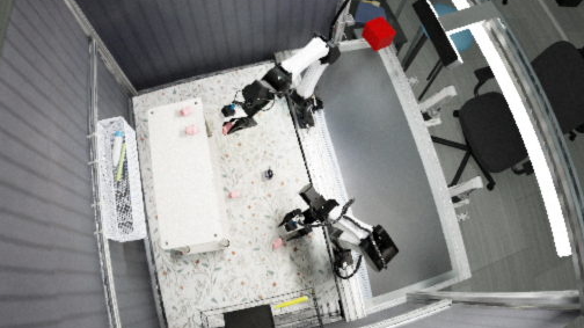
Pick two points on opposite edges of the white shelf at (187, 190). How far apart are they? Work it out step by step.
True size ~ 57.4 cm
Opposite edges: (174, 103), (197, 252)
Apparent size = sqrt((197 - 174)**2 + (252 - 103)**2) = 151 px
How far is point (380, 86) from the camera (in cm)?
155.5
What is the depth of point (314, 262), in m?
1.37
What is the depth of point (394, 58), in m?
1.60
